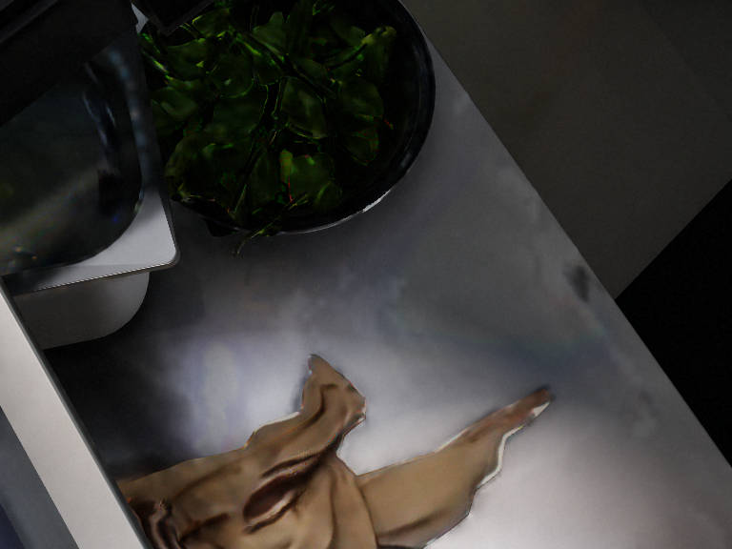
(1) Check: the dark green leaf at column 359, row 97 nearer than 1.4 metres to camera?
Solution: Yes
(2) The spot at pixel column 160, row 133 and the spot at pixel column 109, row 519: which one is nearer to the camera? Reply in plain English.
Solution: That would be the spot at pixel column 109, row 519.
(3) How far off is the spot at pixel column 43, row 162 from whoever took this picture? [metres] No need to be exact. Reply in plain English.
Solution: 0.81 metres from the camera.
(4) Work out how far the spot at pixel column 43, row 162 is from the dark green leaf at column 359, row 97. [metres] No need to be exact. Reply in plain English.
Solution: The distance is about 0.19 metres.
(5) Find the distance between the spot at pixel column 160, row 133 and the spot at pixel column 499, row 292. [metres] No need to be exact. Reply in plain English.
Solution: It's about 0.21 metres.
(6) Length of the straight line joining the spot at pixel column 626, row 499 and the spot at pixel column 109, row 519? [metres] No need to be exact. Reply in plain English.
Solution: That's roughly 0.47 metres.
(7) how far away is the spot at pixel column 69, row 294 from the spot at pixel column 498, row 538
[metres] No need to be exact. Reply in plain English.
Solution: Straight line: 0.27 metres.
